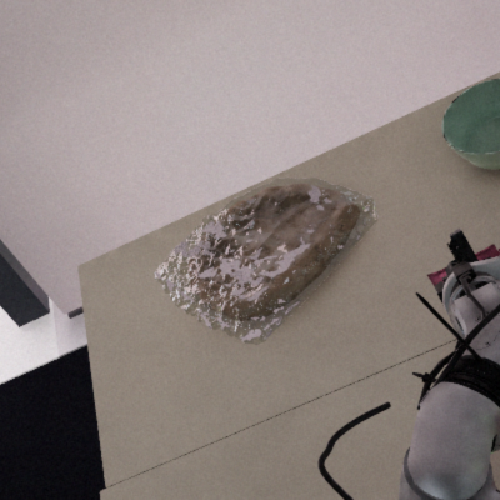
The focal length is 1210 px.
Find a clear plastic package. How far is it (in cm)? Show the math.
Position in the image: (299, 224)
Edges: (197, 317), (330, 183)
Span in the image = √((330 − 197)² + (317 − 183)²) = 189 px
Real span ≈ 25.3 cm
Distance = focal length × real span / span in the image = 1210 × 25.3 / 189 = 162.0 cm
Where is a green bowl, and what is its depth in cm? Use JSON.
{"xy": [493, 140], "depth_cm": 160.6}
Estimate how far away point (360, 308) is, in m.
1.53
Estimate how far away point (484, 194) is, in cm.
156.1
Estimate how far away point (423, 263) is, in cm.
153.2
